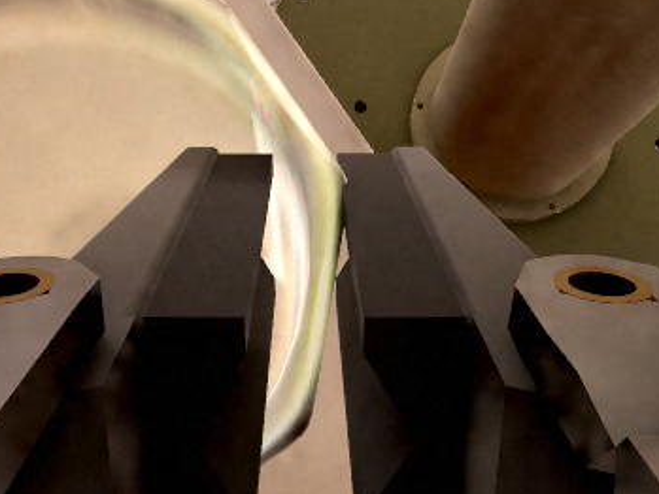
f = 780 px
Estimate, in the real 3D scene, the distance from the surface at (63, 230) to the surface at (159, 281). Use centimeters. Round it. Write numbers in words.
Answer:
thirteen centimetres
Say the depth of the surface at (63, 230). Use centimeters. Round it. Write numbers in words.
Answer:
eighteen centimetres
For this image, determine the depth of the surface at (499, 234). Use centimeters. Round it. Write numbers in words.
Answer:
seven centimetres
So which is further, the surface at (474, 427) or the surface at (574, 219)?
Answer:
the surface at (574, 219)
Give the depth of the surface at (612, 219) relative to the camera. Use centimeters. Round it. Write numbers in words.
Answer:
seventy-four centimetres
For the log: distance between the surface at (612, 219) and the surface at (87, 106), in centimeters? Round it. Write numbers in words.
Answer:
sixty-eight centimetres
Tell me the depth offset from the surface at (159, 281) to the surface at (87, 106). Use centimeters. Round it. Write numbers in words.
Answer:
seven centimetres
